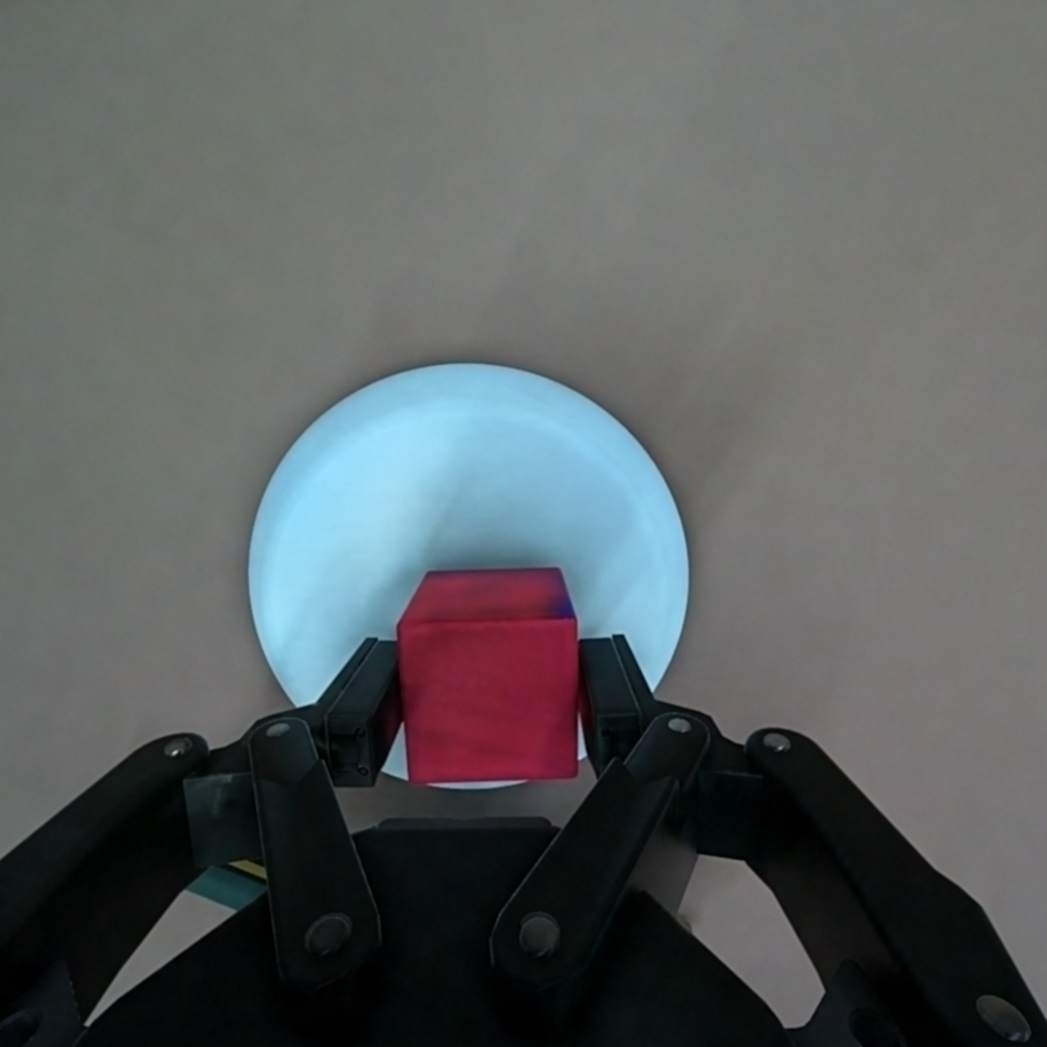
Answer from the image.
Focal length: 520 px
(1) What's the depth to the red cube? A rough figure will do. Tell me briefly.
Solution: The distance from the camera to the red cube is 0.14 metres.
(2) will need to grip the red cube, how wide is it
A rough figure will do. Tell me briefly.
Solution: Side to side, the width of the red cube is about 0.05 metres.
